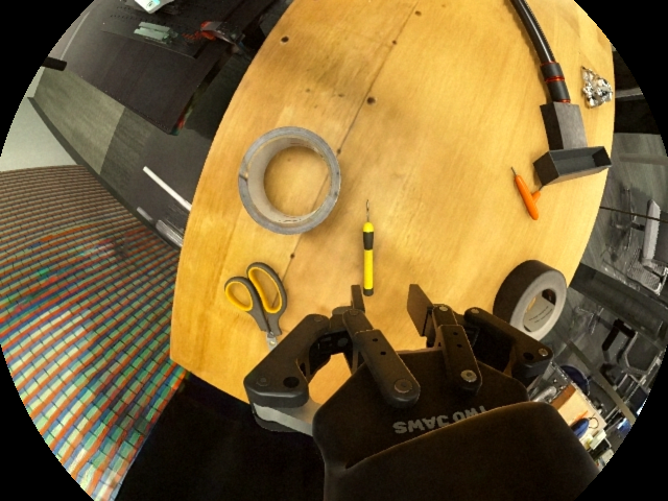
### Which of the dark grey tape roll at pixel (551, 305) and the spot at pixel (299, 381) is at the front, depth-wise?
spot at pixel (299, 381)

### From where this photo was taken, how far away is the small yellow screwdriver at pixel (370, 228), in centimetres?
24.9

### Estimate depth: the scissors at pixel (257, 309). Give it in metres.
0.278

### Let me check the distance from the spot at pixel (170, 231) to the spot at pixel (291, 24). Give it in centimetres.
116.4

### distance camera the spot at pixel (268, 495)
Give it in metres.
0.316

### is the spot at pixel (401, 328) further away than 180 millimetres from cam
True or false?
true

